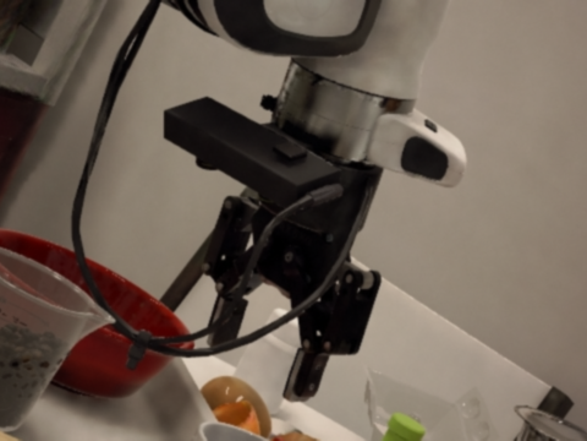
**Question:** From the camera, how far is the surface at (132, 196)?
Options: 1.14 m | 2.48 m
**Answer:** 2.48 m

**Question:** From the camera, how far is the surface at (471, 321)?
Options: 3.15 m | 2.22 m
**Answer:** 2.22 m

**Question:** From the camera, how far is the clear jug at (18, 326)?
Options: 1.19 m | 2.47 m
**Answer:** 1.19 m

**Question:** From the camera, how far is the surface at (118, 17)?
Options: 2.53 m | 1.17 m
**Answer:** 2.53 m

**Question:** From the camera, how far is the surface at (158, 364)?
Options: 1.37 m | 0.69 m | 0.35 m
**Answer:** 1.37 m

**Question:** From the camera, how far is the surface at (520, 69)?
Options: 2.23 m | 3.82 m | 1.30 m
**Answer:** 2.23 m

